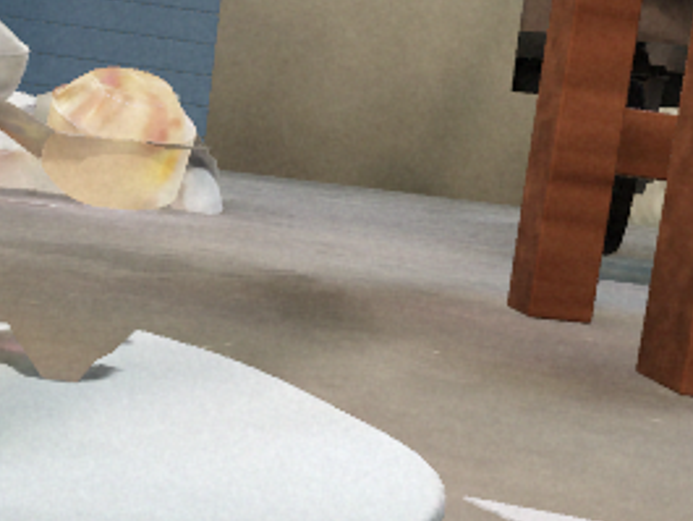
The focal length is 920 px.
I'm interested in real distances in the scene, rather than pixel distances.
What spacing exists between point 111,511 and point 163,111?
0.768 metres

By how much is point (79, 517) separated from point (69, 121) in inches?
30.02

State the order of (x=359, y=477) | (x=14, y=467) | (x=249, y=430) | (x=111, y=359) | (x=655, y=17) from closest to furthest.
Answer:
(x=14, y=467)
(x=359, y=477)
(x=249, y=430)
(x=111, y=359)
(x=655, y=17)

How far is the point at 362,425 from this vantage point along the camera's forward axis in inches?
10.85

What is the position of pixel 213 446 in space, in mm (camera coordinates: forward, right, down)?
(234, -34, 47)

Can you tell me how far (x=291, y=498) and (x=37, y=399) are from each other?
0.086 meters

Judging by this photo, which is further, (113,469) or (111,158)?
(111,158)

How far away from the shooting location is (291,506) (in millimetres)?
203

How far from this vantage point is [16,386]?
0.260 meters

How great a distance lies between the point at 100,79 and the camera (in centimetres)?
89.7

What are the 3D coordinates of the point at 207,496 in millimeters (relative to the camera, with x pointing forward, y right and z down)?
(200, -30, 51)

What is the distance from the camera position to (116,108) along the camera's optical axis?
34.78 inches

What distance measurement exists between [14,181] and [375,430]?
0.820 meters

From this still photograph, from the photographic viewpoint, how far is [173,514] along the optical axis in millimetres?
187

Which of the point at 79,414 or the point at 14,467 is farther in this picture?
the point at 79,414

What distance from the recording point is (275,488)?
212mm

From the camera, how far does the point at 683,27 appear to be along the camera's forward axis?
0.786m
